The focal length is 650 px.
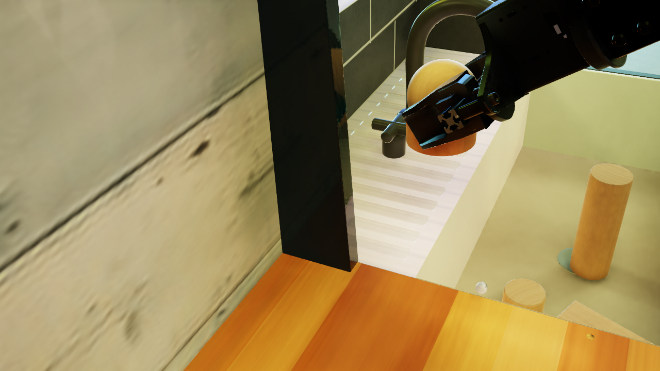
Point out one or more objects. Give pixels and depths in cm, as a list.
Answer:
- tall wooden post (603, 234): 48.1 cm

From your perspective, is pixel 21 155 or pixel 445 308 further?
pixel 445 308

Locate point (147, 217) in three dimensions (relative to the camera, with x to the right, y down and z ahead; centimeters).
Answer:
(-7.7, 1.4, 27.5)

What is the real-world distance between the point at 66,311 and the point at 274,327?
0.130 m

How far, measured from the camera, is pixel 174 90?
10.74 inches

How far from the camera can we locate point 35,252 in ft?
0.735

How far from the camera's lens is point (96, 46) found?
0.228 m

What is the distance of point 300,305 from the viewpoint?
0.364m

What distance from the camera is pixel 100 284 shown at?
25.8 cm

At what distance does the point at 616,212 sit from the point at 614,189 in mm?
21

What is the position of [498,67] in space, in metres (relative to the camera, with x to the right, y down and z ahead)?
(0.082, -0.058, 0.319)

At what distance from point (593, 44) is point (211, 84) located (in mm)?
173

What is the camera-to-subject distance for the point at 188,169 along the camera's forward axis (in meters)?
0.295

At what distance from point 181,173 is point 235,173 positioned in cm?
4.6

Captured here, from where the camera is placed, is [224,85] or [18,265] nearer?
[18,265]

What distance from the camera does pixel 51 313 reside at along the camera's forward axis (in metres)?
0.237

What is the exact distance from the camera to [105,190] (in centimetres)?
24.9

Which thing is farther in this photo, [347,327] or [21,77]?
[347,327]
